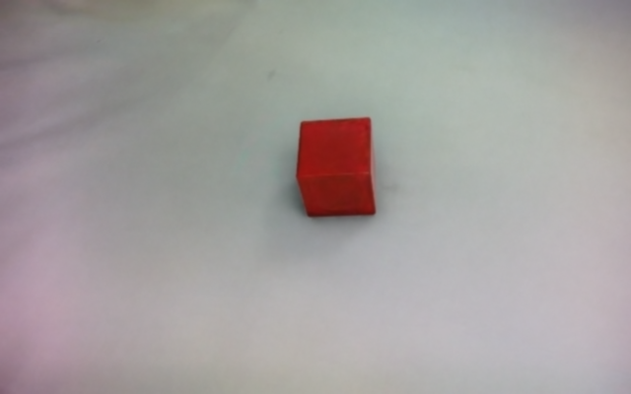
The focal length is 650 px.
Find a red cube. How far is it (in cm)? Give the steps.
Pixel: (338, 175)
Endpoints: (333, 119), (337, 215)
Apparent span = sqrt((337 - 333)^2 + (215 - 119)^2) = 96 px
Real span: about 6.8 cm
Distance from the camera = focal length * real span / apparent span = 650 * 6.8 / 96 = 46.0 cm
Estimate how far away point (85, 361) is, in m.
0.426
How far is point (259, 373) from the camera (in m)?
0.403
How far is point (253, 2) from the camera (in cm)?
61.0
